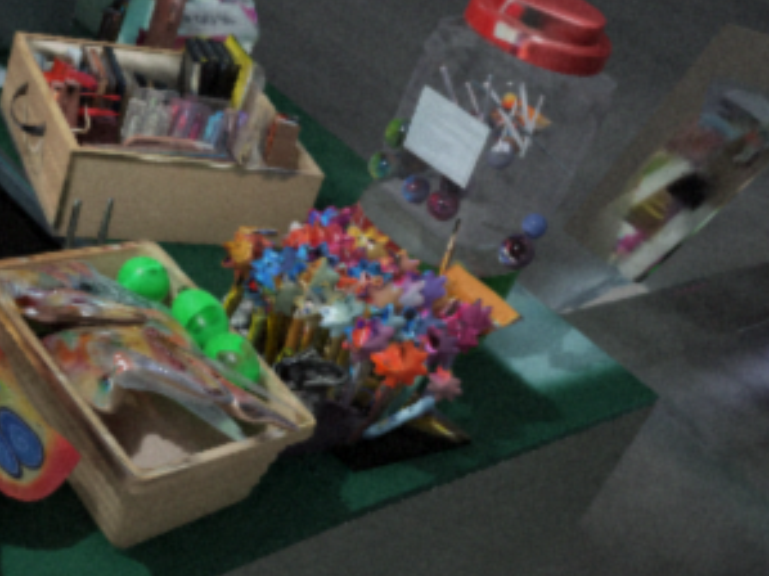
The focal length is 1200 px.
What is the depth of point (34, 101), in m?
1.22
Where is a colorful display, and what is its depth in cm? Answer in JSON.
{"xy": [392, 448], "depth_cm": 104.4}
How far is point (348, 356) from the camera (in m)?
1.06
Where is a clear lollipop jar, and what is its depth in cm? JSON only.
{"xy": [484, 165], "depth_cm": 104.9}
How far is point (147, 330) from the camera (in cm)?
91.1
